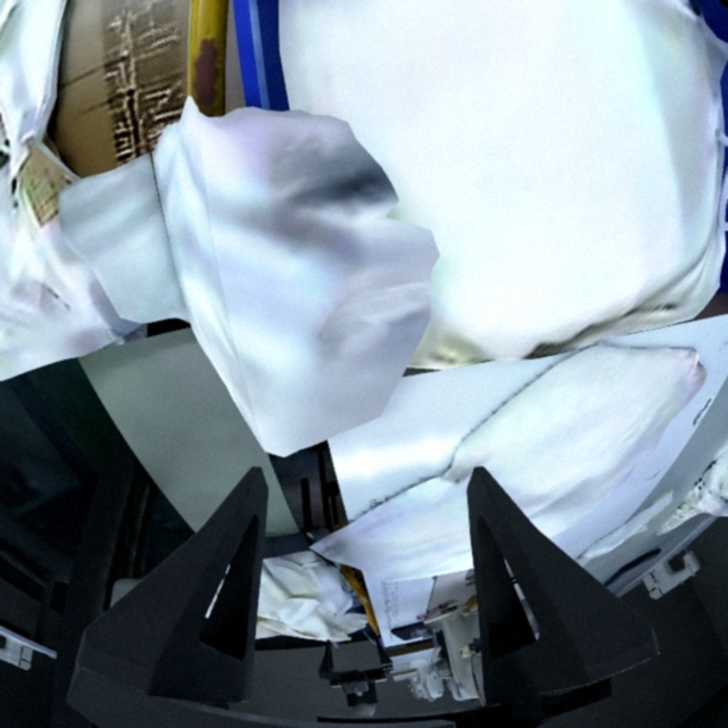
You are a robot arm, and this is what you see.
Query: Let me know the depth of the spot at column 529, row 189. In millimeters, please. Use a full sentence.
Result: The spot at column 529, row 189 has a depth from the camera of 155 millimetres.
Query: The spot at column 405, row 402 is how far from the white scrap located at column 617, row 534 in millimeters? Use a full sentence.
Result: Between the white scrap located at column 617, row 534 and the spot at column 405, row 402, the distance is 690 millimetres.
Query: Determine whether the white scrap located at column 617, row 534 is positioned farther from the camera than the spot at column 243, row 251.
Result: yep
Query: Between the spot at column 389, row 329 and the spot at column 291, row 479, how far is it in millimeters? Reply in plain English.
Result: Straight-line distance, the spot at column 291, row 479 to the spot at column 389, row 329: 1447 millimetres.
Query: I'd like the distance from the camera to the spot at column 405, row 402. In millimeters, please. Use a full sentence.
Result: The spot at column 405, row 402 sits 241 millimetres from the camera.
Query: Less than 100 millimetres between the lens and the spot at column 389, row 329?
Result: nope
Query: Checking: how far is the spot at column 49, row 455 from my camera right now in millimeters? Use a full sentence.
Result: The distance between the camera and the spot at column 49, row 455 comes out to 1205 millimetres.
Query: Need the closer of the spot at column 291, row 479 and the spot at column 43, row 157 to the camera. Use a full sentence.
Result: The nearer to the camera, of the spot at column 291, row 479 and the spot at column 43, row 157, is the spot at column 43, row 157.
